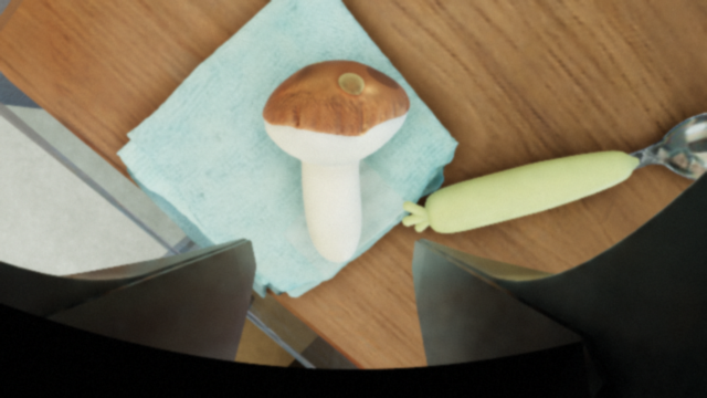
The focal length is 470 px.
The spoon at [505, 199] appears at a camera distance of 20 cm.
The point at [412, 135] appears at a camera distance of 20 cm.
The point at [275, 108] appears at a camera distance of 17 cm.
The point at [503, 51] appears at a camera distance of 20 cm.
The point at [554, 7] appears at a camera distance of 20 cm.
